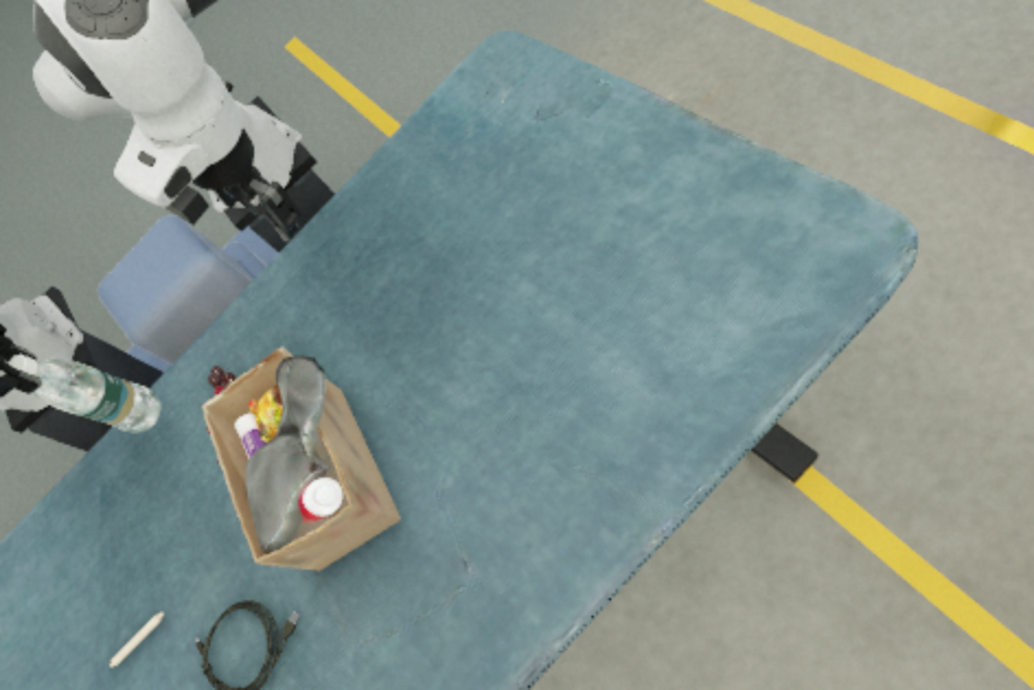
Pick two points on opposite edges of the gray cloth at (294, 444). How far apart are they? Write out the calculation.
Physical size ≈ 21.8 cm
Edges: (261, 549), (320, 365)
Size in pixels = √((320 - 261)² + (549 - 365)²) = 193 px
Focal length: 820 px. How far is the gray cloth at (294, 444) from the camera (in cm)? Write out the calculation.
Depth = focal length × physical size / size in pixels = 820 × 21.8 / 193 = 92.6 cm
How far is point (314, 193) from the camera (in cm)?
137.3
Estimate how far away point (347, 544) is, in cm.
100.1
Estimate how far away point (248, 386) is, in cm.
104.1
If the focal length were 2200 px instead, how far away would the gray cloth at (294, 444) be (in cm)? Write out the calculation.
Depth = focal length × physical size / size in pixels = 2200 × 21.8 / 193 = 248.5 cm
